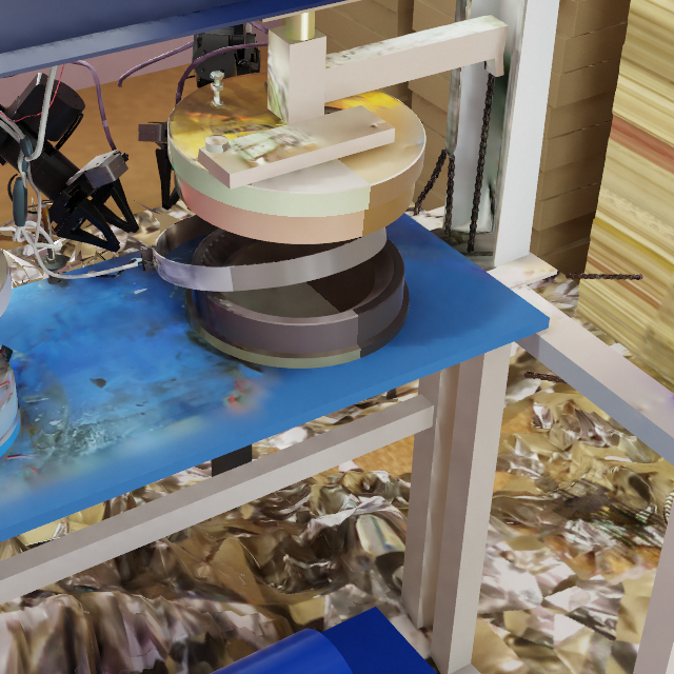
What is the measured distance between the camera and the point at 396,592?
2398mm

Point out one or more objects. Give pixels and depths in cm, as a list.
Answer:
- metal band (175,237): 188.4 cm
- dark chain (471,243): 193.6 cm

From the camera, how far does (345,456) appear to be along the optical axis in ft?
6.725

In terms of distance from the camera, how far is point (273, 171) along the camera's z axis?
1.559 metres

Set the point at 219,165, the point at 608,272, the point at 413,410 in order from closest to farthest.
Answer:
the point at 219,165 < the point at 413,410 < the point at 608,272

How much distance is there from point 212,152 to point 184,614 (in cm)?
87.6

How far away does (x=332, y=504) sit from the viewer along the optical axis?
2.616 m

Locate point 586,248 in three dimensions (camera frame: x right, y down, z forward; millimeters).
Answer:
(627, -224, 3475)

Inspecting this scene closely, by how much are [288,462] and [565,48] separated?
146.8 centimetres

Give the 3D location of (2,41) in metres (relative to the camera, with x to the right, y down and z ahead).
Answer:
(-0.320, -0.283, 1.320)

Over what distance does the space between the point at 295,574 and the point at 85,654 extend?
48.3 centimetres

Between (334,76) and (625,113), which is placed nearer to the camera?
(334,76)

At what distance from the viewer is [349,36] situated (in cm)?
376.7

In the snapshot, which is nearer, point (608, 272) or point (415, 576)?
point (415, 576)

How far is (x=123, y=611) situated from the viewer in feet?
6.912

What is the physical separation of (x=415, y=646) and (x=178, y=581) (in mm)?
440

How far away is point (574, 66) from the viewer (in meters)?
3.108

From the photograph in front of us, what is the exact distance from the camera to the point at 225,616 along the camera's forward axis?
7.226 ft
